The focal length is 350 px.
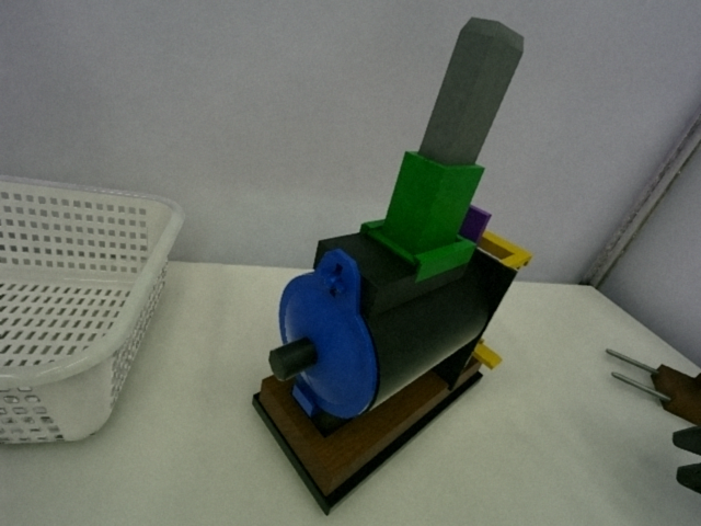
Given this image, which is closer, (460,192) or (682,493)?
(460,192)

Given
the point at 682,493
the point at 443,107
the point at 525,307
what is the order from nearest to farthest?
the point at 443,107 < the point at 682,493 < the point at 525,307

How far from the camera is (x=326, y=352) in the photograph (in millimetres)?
220

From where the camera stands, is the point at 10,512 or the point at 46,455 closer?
the point at 10,512

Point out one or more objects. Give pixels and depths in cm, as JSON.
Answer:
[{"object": "white plastic basket", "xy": [76, 390], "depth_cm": 22.8}, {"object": "black cylinder", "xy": [421, 368], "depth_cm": 24.4}, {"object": "flue", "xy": [482, 58], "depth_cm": 17.9}, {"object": "sleeve", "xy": [418, 189], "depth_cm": 21.5}, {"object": "blue disc", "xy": [324, 346], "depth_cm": 22.0}]

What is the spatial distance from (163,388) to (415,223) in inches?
10.96

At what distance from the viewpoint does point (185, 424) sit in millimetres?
301

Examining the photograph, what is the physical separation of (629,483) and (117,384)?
0.49 m

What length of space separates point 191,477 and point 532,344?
46.6cm

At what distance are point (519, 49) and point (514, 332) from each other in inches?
17.12

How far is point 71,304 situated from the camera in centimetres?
37.7

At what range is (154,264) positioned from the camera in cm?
29.5

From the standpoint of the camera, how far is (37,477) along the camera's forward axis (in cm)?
24.6

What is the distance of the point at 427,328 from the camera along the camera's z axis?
9.33 inches

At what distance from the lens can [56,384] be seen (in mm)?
215

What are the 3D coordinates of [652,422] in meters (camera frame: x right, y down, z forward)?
(0.375, 0.198, 0.433)

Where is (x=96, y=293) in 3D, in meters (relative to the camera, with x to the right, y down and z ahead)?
(-0.297, 0.035, 0.408)

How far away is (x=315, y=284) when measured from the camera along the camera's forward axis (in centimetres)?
22.8
